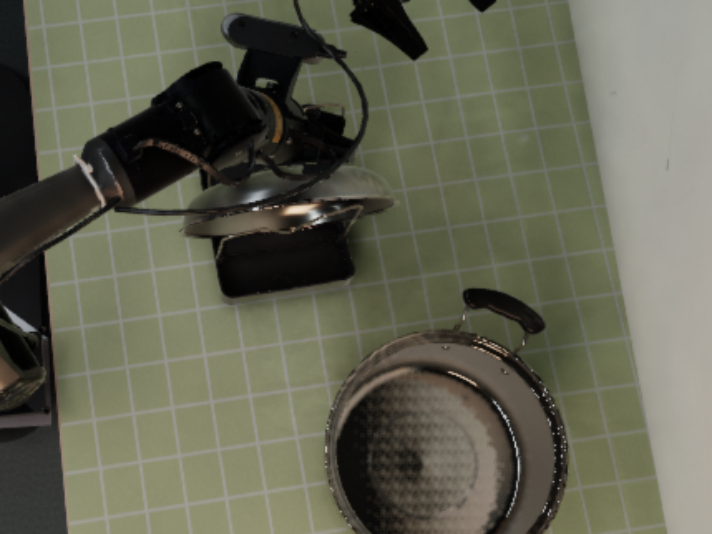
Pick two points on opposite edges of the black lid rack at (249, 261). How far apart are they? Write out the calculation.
Real span ≈ 13.9 cm
Edges: (217, 277), (348, 245)
Apparent span = √((348 − 217)² + (277 − 245)²) = 135 px
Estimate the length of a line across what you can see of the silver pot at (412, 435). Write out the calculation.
Real span ≈ 22.9 cm
Edges: (325, 479), (565, 433)
Apparent span = √((565 − 325)² + (479 − 433)²) = 244 px
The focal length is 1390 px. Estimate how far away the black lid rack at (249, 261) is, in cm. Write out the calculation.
Depth = focal length × real span ÷ apparent span = 1390 × 13.9 ÷ 135 = 143.1 cm
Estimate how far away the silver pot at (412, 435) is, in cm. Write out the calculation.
Depth = focal length × real span ÷ apparent span = 1390 × 22.9 ÷ 244 = 130.5 cm
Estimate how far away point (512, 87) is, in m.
1.518
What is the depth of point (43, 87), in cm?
147.9
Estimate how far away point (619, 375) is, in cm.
143.3
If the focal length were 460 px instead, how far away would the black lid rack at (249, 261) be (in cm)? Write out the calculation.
Depth = focal length × real span ÷ apparent span = 460 × 13.9 ÷ 135 = 47.4 cm
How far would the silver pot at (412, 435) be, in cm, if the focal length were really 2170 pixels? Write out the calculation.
Depth = focal length × real span ÷ apparent span = 2170 × 22.9 ÷ 244 = 203.7 cm
